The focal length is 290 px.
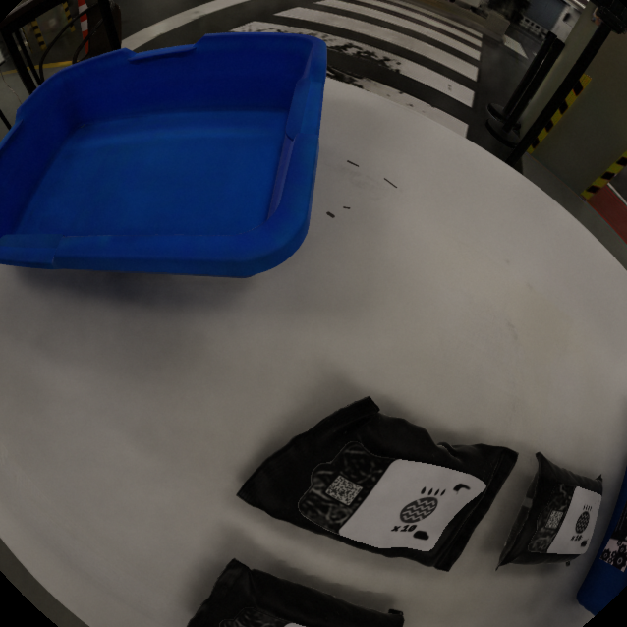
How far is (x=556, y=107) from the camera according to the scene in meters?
0.67

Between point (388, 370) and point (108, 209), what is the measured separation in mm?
244

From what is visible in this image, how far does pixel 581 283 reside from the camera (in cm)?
21.5

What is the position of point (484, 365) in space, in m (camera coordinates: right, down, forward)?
(0.121, 0.038, 0.179)

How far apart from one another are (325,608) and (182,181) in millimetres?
307

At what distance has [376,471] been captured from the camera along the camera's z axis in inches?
4.49

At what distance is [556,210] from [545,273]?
114 millimetres

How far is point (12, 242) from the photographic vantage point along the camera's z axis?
101 mm

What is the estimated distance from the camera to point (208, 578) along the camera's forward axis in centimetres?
12.0

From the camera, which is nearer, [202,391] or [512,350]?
[202,391]

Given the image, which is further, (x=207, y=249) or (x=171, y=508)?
(x=171, y=508)

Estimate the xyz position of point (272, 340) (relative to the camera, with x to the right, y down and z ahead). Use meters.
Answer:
(-0.024, 0.016, 0.171)

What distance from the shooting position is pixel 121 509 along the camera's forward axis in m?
0.13

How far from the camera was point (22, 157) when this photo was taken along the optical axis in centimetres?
15.4

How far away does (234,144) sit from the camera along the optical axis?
21.4cm

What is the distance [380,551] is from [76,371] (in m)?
0.22

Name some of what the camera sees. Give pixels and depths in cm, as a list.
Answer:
- black packet [534, 534]: 11.6 cm
- blue bin [176, 183]: 19.7 cm

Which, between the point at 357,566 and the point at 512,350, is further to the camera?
the point at 512,350
